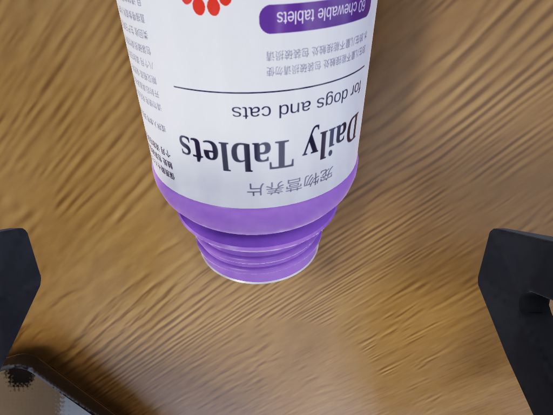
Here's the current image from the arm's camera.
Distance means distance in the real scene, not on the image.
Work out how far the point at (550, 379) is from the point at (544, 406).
5 millimetres
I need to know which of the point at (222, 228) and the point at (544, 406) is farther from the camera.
the point at (222, 228)
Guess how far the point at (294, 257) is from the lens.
120 millimetres
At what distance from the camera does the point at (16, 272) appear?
82 millimetres
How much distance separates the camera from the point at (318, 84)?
79 millimetres
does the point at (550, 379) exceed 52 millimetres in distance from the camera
yes
